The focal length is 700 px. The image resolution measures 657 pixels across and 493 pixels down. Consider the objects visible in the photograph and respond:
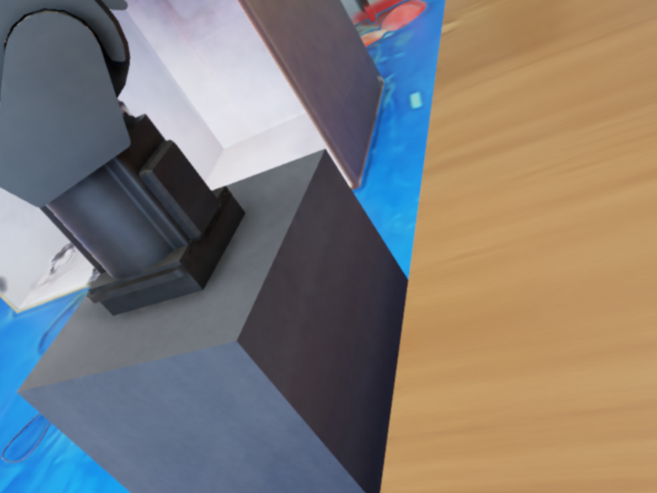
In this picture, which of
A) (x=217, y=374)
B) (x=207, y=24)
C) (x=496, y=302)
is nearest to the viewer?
(x=496, y=302)

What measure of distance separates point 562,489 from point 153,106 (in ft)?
6.923

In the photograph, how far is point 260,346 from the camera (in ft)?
0.948

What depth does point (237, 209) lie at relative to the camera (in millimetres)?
363

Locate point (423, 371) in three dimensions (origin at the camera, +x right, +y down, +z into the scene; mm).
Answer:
(21, 28, 157)

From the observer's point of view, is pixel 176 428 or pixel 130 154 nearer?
pixel 130 154

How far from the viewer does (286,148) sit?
82.09 inches

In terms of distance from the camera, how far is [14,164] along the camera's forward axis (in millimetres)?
280

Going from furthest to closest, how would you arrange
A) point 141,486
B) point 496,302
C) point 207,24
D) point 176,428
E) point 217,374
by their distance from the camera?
1. point 207,24
2. point 141,486
3. point 176,428
4. point 217,374
5. point 496,302

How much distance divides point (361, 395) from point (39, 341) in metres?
1.826

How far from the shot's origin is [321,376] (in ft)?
1.053

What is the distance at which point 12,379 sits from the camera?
1868 mm

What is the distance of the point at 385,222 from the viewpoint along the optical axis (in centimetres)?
152.3

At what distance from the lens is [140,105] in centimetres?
204.6

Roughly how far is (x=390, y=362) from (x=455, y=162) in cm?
19.8

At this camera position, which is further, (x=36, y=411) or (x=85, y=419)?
(x=36, y=411)

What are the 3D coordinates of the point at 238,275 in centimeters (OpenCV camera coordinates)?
(-4.1, 1.3, 31.8)

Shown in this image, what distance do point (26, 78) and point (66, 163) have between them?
36 millimetres

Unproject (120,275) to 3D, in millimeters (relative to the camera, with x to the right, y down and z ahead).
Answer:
(-98, 14, 334)

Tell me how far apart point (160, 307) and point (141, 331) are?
15 mm

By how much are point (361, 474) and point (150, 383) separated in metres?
0.107

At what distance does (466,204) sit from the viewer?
188 millimetres

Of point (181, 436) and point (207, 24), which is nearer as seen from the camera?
point (181, 436)
